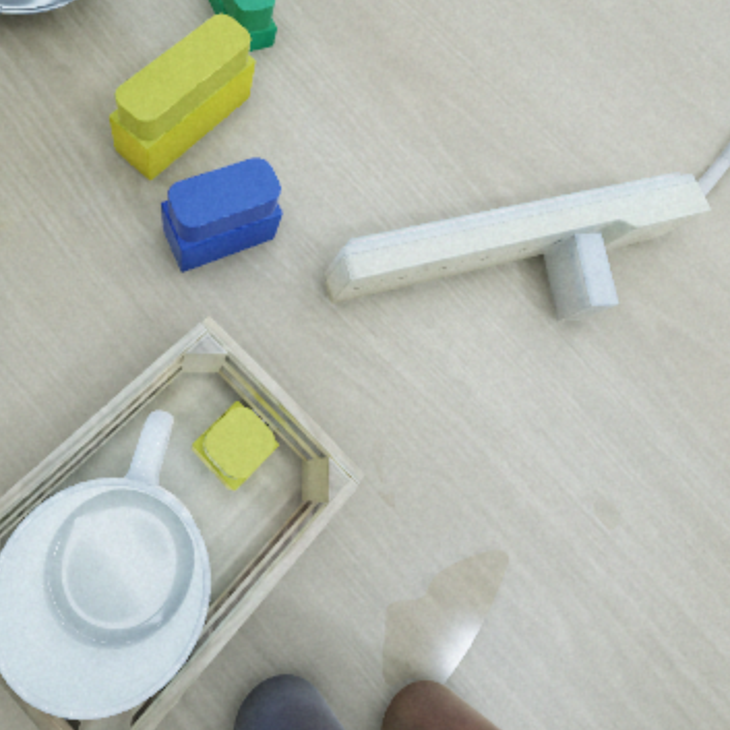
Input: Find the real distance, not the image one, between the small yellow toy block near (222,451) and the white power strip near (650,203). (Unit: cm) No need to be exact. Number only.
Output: 31
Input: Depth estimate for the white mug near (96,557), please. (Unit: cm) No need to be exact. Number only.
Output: 29
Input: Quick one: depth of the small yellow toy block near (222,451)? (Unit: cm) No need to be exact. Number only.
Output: 28
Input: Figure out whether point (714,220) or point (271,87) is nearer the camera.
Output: point (271,87)
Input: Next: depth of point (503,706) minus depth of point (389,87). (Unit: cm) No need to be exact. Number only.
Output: -6
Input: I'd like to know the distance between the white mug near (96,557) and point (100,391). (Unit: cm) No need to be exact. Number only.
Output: 8
